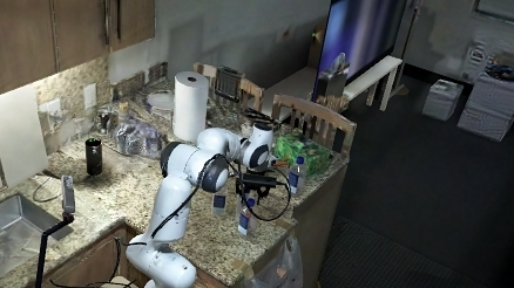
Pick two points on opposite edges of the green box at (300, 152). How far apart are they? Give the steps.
Physical size ~ 24.7 cm
Edges: (279, 138), (323, 168)
Size in the image = sqrt((323 - 279)**2 + (168 - 138)**2) = 53 px
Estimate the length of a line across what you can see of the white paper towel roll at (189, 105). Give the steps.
Physical size ~ 32.5 cm
Edges: (188, 140), (192, 71)
Size in the image = sqrt((192 - 188)**2 + (140 - 71)**2) = 69 px
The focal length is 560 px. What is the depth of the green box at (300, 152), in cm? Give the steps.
Distance = focal length * physical size / size in the image = 560 * 24.7 / 53 = 261.0 cm
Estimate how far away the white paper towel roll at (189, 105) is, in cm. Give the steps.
Distance = focal length * physical size / size in the image = 560 * 32.5 / 69 = 263.8 cm
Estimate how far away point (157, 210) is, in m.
1.642
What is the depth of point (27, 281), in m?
2.065
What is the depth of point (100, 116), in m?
2.830
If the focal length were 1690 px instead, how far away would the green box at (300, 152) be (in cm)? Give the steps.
Distance = focal length * physical size / size in the image = 1690 * 24.7 / 53 = 787.6 cm
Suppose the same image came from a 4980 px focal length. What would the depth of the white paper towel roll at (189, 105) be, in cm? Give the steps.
Distance = focal length * physical size / size in the image = 4980 * 32.5 / 69 = 2345.7 cm
